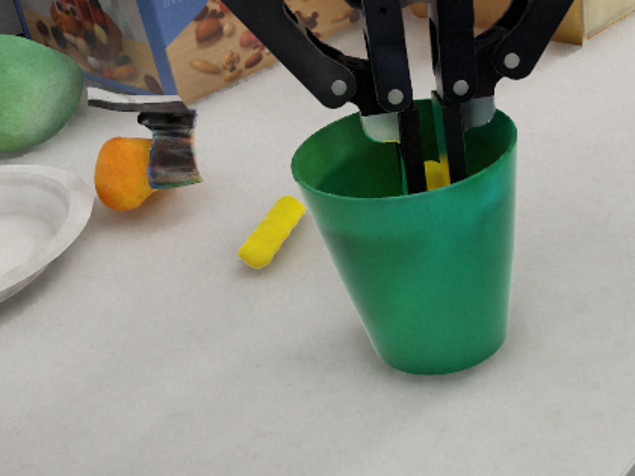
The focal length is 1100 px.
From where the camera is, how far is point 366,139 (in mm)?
416

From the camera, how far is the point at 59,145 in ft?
2.20

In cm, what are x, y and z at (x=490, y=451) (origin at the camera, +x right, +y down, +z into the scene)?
(5.7, 7.0, 36.1)

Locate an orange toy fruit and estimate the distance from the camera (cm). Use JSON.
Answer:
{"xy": [117, 186], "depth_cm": 54.5}

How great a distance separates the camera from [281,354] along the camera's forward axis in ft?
1.42

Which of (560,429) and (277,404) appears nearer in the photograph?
(560,429)

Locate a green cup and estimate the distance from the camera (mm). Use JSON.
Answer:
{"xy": [428, 299], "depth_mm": 374}

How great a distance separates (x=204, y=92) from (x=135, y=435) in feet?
1.07

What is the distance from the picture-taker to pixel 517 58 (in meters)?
0.36

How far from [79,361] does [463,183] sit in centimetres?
19.3

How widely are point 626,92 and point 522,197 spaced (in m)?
0.12

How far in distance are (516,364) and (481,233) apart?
0.06 meters

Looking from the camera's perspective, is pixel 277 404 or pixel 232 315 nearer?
pixel 277 404

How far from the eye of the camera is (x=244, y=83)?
2.298 ft

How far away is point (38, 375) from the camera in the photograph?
0.46 metres

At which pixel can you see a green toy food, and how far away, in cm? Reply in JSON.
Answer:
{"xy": [5, 92], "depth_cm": 65.1}

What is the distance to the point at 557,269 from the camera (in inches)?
17.51

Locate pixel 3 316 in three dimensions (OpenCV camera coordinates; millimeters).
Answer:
(-142, 35, 503)

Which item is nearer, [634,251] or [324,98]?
[324,98]

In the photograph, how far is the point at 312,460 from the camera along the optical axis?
14.76 inches

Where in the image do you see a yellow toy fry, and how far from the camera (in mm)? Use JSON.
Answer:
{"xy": [289, 216], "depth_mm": 514}
